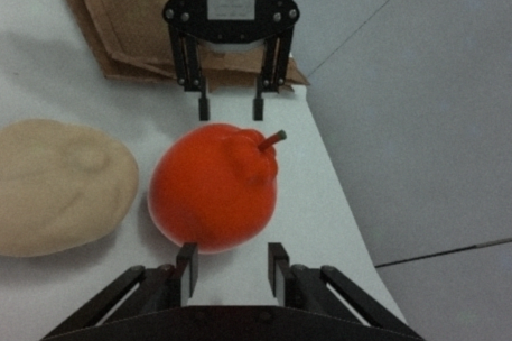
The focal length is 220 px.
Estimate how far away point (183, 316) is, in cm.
5.1
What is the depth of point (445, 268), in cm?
24.0
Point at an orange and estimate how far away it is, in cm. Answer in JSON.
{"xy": [214, 176], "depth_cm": 10.5}
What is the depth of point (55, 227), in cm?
7.8
